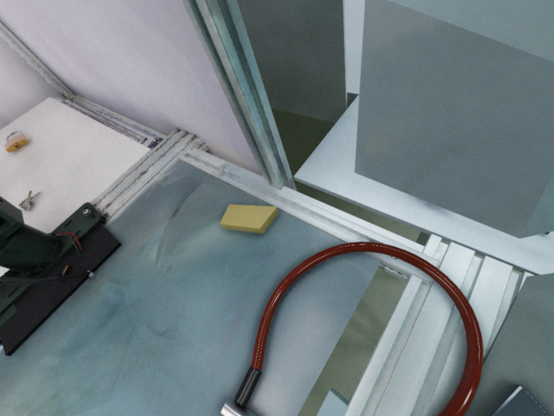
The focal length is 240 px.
the yellow block at pixel (255, 223) depth value ... 0.308 m.
the spot at pixel (26, 386)-the brass padlock at pixel (18, 143) closer to camera ... The spot at pixel (26, 386).
camera-to-spot at pixel (270, 255) distance ... 0.296 m.
viewer distance to the spot at pixel (155, 79) ... 0.402 m.
the spot at pixel (324, 147) vs the spot at pixel (263, 108) nearer ... The spot at pixel (263, 108).
the spot at pixel (4, 335) compared to the spot at pixel (341, 263), nearer ... The spot at pixel (341, 263).
est. distance the yellow block at pixel (255, 223) to the spot at pixel (263, 108) ... 0.137 m.
